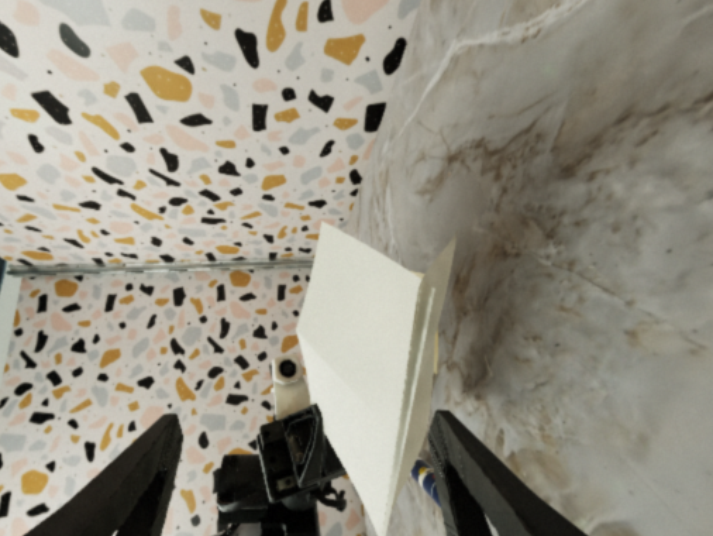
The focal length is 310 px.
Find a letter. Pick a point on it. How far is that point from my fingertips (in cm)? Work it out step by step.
Where the fingertips would meet: pixel (306, 426), depth ≈ 9.8 cm
Letter: pixel (365, 380), depth ≈ 19.0 cm
Ahead = object depth - fingertip depth = 19.0 - 9.8 = 9.2 cm
Right of the fingertips ≈ 3.2 cm
Down from the fingertips ≈ 1.5 cm
Distance = sqrt(ahead^2 + right^2 + down^2) = sqrt(9.2^2 + 3.2^2 + 1.5^2) = 9.9 cm
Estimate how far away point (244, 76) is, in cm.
45.7
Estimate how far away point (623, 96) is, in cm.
15.2
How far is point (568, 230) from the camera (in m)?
0.18
